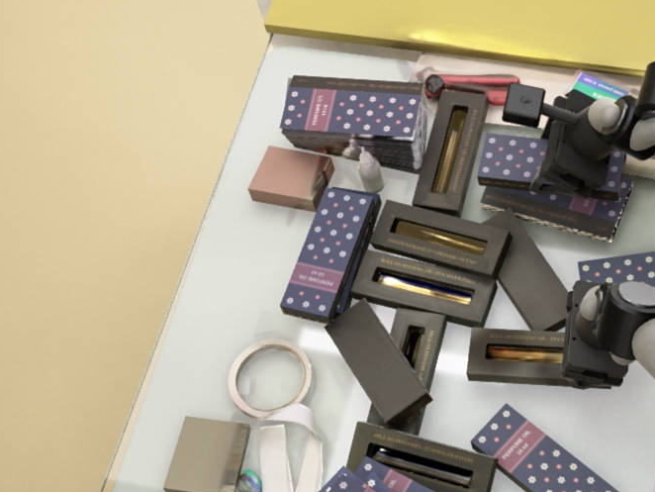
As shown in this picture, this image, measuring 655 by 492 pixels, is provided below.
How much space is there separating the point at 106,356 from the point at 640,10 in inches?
46.04

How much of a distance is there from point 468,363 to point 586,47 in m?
0.452

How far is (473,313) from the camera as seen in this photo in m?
2.154

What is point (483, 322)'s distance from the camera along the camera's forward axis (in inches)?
84.87

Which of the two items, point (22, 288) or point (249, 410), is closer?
point (249, 410)

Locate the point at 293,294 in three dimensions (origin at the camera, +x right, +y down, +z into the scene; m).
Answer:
(-0.040, 0.056, 2.179)

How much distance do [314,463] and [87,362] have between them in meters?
1.035

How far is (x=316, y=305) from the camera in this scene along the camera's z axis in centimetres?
216.7

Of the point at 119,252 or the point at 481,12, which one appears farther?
the point at 119,252

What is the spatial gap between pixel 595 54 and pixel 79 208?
1.215 metres

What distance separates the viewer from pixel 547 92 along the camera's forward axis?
2300 millimetres

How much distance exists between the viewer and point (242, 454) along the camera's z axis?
2130 mm

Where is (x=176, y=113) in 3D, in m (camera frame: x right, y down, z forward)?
(-0.265, -0.233, 3.292)

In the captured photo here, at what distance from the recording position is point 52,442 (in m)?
3.017

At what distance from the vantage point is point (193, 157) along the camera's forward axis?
323.9 centimetres

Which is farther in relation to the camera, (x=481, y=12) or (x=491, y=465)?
(x=481, y=12)

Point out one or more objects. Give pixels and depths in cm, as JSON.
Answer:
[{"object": "flat sleeve", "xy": [395, 118], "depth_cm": 223.0}, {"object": "gold bottle", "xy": [455, 139], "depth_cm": 227.0}]

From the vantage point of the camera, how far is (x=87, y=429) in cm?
301.8
